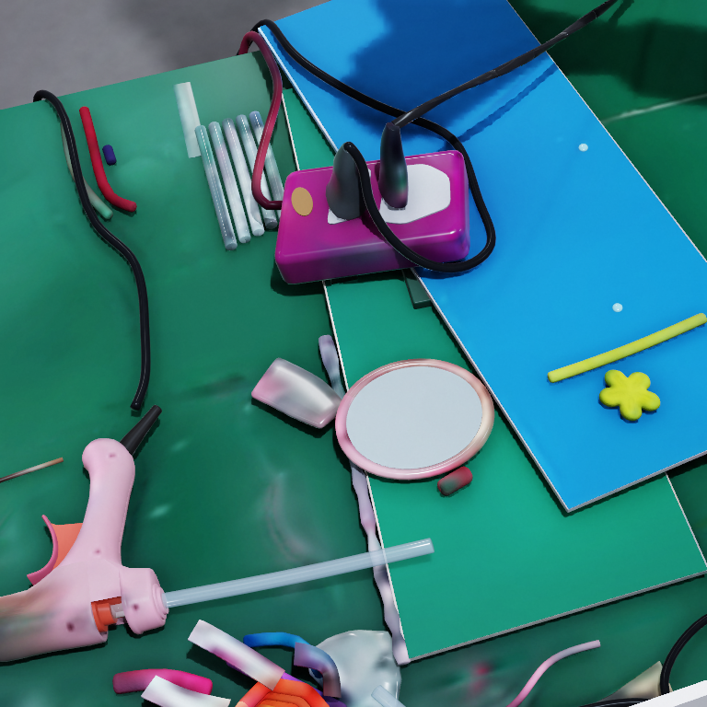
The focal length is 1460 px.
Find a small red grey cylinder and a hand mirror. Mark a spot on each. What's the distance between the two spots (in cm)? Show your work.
Small red grey cylinder: pixel (450, 483), depth: about 77.0 cm
Hand mirror: pixel (388, 419), depth: about 79.3 cm
Offset across the image: about 4.6 cm
Depth offset = 79.3 - 77.0 = 2.3 cm
Total distance = sqrt(offset across the image^2 + depth offset^2) = sqrt(4.6^2 + 2.3^2) = 5.1 cm
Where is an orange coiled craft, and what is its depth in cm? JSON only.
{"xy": [301, 691], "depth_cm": 70.9}
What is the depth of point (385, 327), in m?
0.838
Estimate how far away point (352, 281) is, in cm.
85.7
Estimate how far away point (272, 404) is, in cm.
80.9
